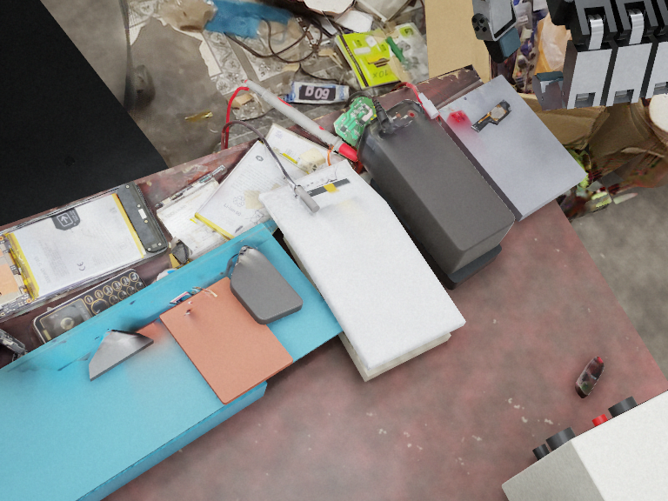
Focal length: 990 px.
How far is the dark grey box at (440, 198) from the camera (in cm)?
86.7
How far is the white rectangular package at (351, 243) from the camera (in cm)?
86.0
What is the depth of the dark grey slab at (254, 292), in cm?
84.9
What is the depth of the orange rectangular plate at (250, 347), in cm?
80.5
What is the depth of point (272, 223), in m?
0.865
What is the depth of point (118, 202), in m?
0.852
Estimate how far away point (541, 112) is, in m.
1.644
